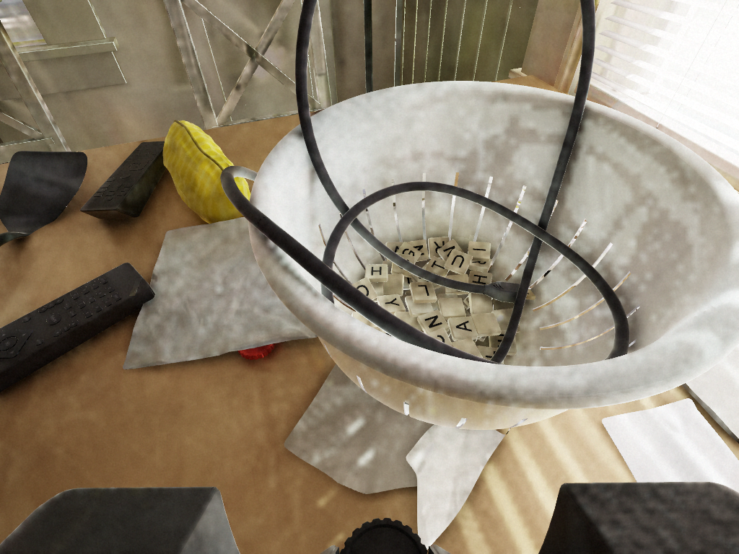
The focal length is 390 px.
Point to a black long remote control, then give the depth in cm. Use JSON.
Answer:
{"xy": [97, 299], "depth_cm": 34.3}

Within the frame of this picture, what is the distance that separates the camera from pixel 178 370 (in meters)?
0.313

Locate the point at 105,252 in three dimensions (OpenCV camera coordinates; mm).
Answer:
(-282, -26, 412)

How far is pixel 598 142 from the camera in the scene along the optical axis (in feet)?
0.857

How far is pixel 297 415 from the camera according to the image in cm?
28.6

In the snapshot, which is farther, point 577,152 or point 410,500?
point 577,152

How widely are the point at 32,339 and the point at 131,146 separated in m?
0.362

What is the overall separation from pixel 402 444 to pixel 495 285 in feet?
0.474

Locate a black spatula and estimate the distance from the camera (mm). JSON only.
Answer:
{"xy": [42, 177], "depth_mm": 474}

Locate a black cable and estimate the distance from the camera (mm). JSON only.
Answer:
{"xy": [359, 305], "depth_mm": 151}

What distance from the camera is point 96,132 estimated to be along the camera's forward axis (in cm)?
124.8

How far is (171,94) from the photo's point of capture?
1.245m

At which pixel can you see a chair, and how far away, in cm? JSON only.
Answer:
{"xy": [195, 74], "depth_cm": 97.7}

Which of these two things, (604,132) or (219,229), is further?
(219,229)

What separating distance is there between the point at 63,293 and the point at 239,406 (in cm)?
23.0

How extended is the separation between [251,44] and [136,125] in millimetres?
463

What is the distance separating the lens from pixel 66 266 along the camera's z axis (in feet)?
1.309

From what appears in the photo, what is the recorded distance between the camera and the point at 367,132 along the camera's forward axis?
11.58 inches

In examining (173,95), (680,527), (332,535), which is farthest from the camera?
(173,95)

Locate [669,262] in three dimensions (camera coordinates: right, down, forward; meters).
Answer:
(0.166, -0.008, 0.213)

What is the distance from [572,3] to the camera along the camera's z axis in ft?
2.168
